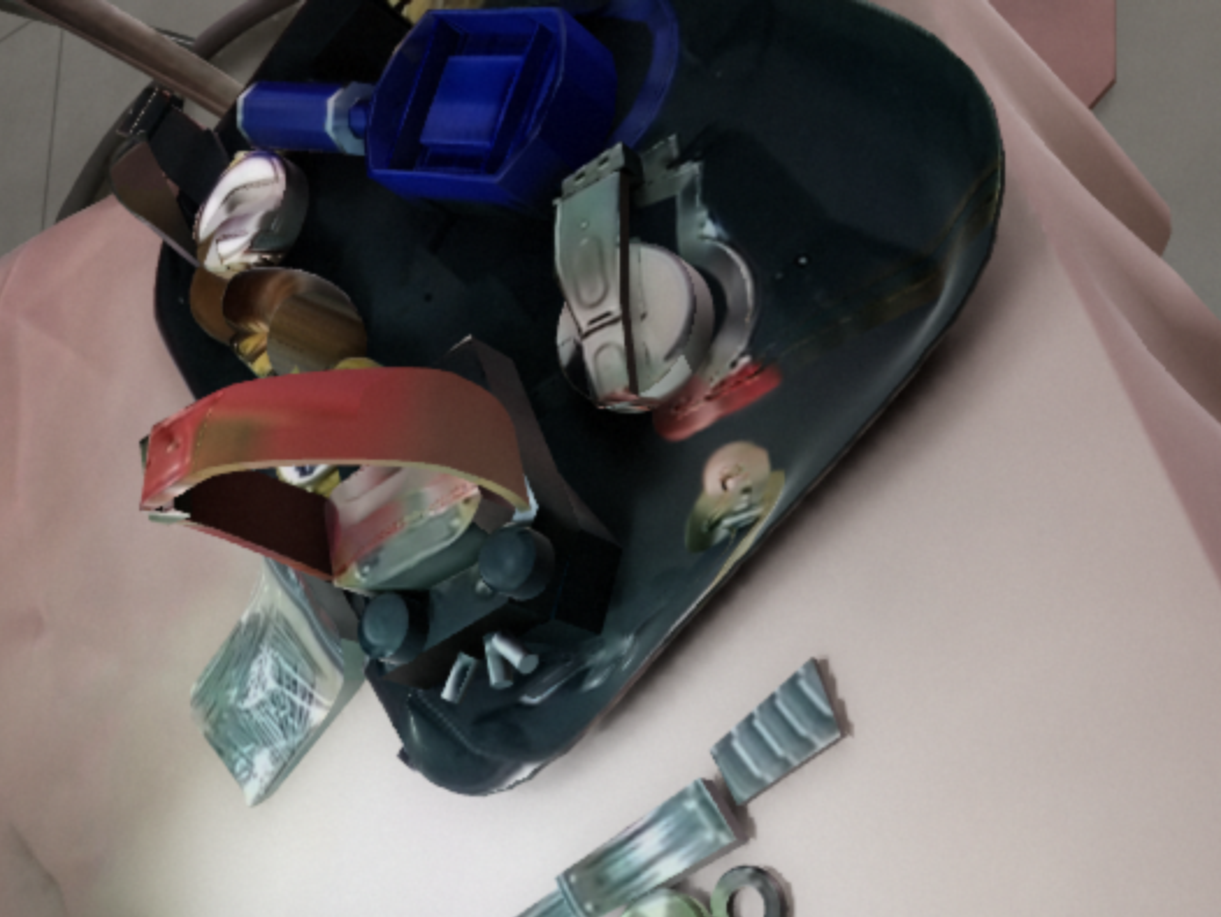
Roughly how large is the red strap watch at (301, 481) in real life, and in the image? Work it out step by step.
True size ≈ 7.0 cm
Edges: (144, 481), (524, 481)
Apparent size = 524 − 144 = 380 px
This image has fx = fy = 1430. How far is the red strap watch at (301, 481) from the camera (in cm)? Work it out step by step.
Distance from the camera = focal length × true size / apparent size = 1430 × 7.0 / 380 = 26.3 cm
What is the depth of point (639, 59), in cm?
34.9
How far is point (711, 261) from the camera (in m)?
0.32
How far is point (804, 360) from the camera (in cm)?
29.7
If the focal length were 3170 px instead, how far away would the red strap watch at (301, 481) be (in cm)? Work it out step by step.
Distance from the camera = focal length × true size / apparent size = 3170 × 7.0 / 380 = 58.4 cm
